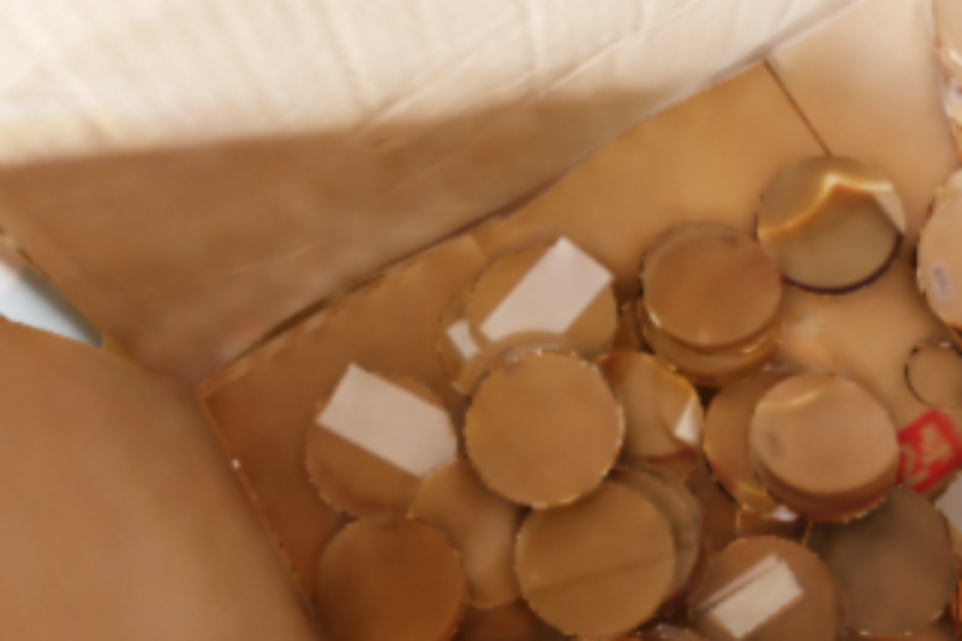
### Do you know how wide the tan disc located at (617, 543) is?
50 mm

